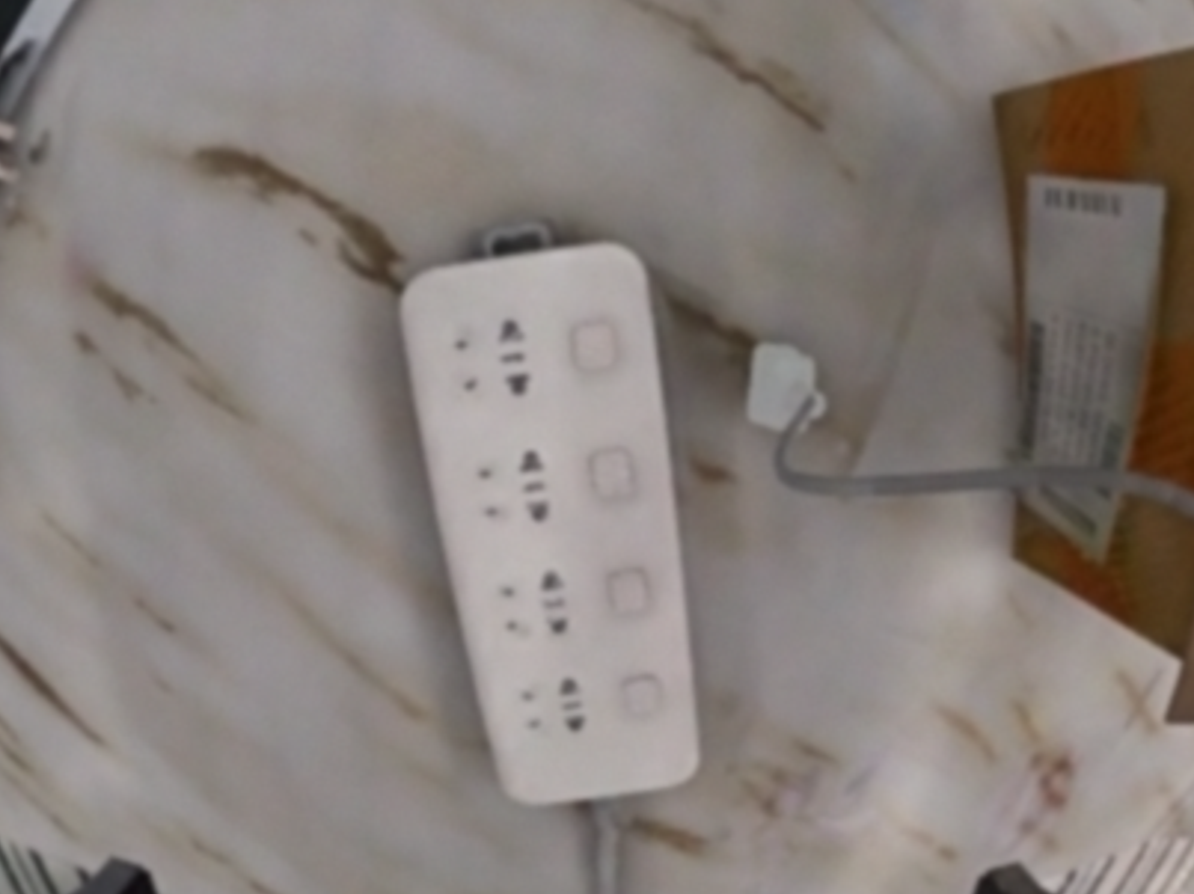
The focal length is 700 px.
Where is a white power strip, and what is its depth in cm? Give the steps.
Pixel: (536, 325)
Edge pixels: (442, 543), (674, 510)
Size in pixels = √((674 − 442)² + (543 − 510)²) = 234 px
True size ≈ 7.6 cm
Distance = focal length × true size / size in pixels = 700 × 7.6 / 234 = 22.7 cm
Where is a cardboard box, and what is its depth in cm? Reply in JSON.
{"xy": [1130, 176], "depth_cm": 16.5}
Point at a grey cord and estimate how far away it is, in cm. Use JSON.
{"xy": [824, 482], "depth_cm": 14.8}
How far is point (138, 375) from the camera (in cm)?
24.0
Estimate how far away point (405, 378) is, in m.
0.24
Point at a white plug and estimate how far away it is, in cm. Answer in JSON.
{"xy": [770, 408], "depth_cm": 21.0}
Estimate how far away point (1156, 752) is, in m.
0.30
